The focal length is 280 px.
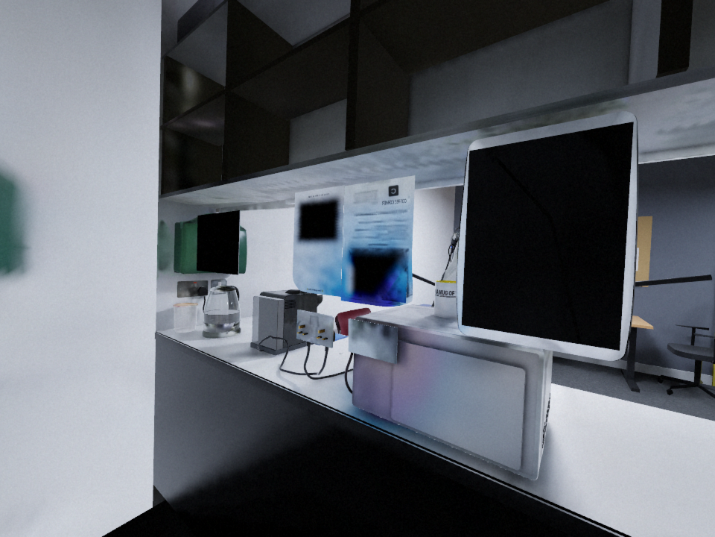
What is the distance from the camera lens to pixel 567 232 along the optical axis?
419 mm

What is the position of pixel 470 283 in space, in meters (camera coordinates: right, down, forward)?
(0.224, 0.030, 0.520)

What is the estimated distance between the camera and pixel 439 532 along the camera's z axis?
561 mm

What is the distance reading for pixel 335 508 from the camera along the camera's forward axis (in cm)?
74.7

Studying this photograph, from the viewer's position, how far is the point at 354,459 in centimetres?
70.5

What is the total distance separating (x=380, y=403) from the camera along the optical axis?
2.233 ft

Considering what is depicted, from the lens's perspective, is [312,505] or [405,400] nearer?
[405,400]

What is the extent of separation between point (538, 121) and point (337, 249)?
0.511 meters

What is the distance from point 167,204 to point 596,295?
178.5cm

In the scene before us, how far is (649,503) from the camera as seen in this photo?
423 millimetres

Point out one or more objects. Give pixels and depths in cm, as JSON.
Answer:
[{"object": "kettle", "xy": [220, 317], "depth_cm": 142.3}, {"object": "socket", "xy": [369, 345], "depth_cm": 67.5}]

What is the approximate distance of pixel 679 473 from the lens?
1.578 feet

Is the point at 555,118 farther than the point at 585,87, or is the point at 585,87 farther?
the point at 585,87

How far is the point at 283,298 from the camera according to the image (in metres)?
1.190

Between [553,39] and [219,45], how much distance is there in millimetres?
1366

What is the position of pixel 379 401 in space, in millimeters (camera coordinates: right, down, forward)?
(61, 327, 682)

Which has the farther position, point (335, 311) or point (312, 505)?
point (335, 311)

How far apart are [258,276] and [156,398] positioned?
2.658 feet
